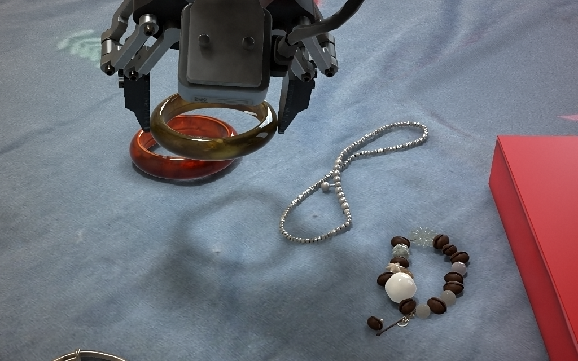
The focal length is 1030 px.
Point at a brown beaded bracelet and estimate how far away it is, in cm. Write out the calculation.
Pixel: (402, 289)
Edges: (378, 277), (461, 292)
Size in pixels = √((461 − 378)² + (292 − 277)²) = 84 px
Physical size ≈ 4.9 cm
Depth = focal length × physical size ÷ size in pixels = 1030 × 4.9 ÷ 84 = 60.1 cm
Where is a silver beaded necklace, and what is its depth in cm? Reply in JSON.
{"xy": [341, 166], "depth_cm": 71.1}
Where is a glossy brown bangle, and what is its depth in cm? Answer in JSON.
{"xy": [215, 149], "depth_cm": 59.0}
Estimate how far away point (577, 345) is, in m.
0.506
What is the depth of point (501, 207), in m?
0.648
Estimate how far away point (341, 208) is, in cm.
66.5
